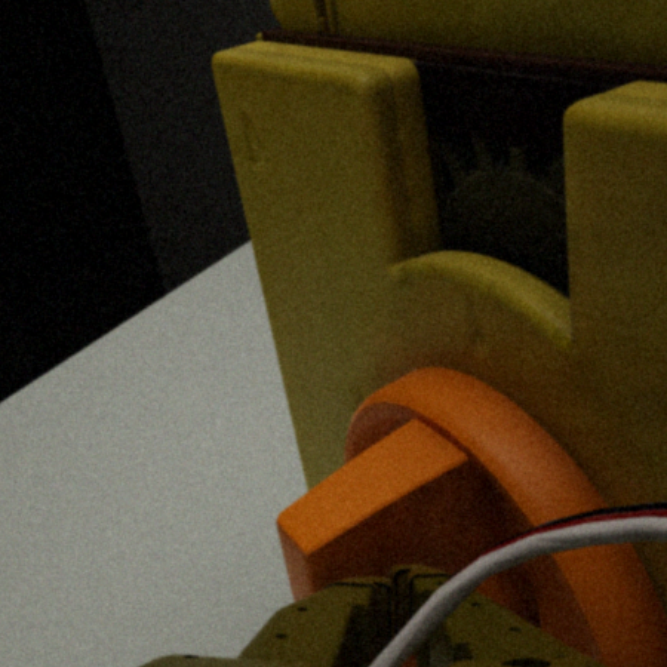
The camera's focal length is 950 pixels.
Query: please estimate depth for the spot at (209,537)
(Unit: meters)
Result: I'd estimate 0.509 m.
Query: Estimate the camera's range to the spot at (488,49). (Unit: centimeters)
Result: About 16.7 cm from the camera.
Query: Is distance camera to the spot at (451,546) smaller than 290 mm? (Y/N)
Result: Y.
